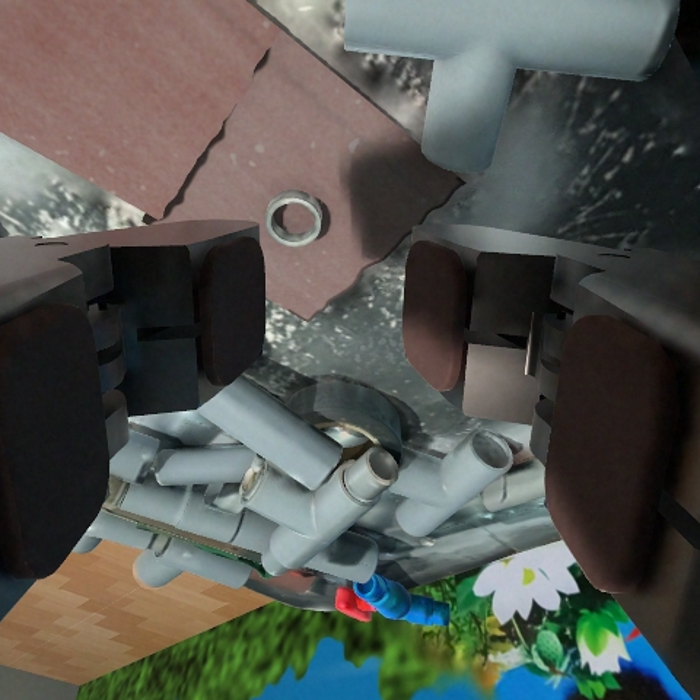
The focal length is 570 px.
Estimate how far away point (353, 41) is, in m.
0.15
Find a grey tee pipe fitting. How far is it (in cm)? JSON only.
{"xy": [298, 540], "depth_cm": 30.7}
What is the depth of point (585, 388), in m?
0.07
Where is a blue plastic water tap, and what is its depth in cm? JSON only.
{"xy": [353, 601], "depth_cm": 43.3}
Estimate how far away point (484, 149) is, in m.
0.17
